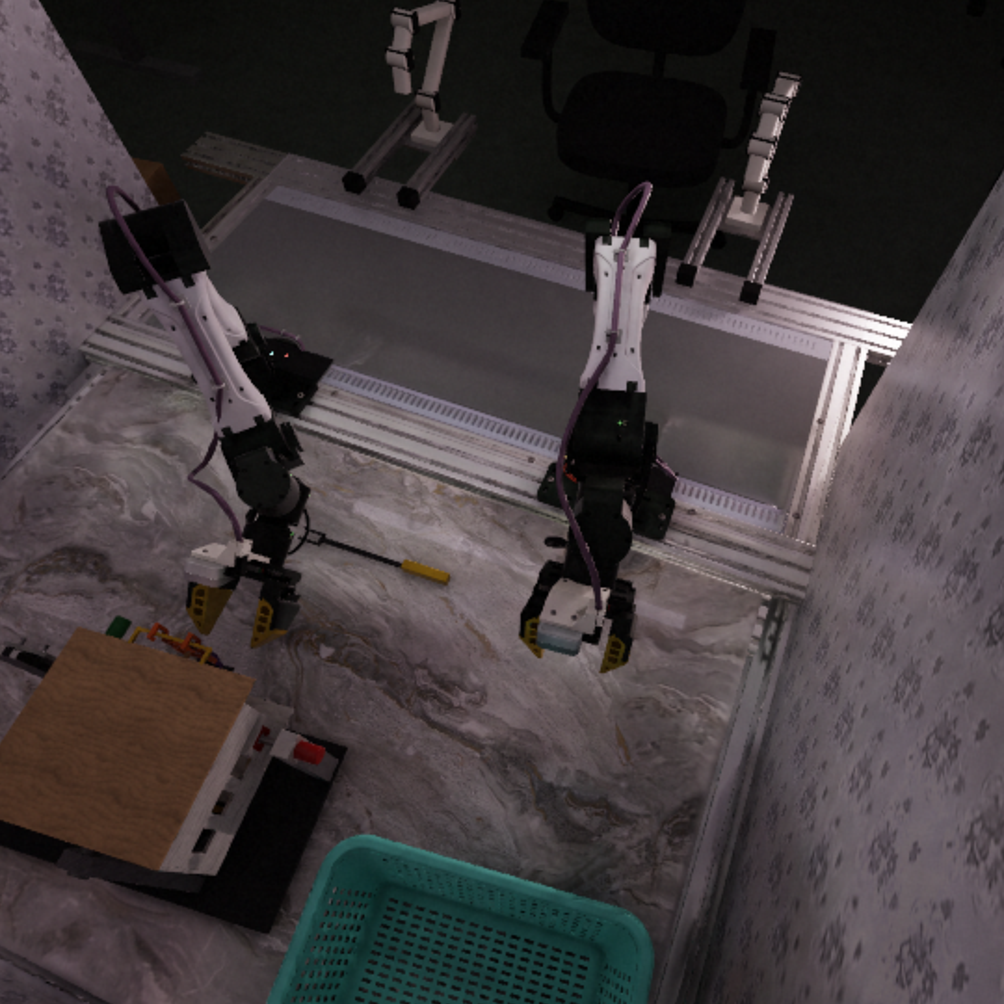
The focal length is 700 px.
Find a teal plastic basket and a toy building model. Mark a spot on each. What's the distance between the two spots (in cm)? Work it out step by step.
Teal plastic basket: pixel (562, 928), depth ~ 75.5 cm
Toy building model: pixel (171, 724), depth ~ 67.8 cm
Offset in the image plane ~ 44.9 cm
Depth offset = 75.5 - 67.8 = 7.7 cm
Distance = sqrt(offset in the image plane**2 + depth offset**2) = sqrt(44.9**2 + 7.7**2) = 45.6 cm
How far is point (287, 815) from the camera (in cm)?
81.9
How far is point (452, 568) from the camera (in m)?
0.992
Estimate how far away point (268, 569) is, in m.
0.822
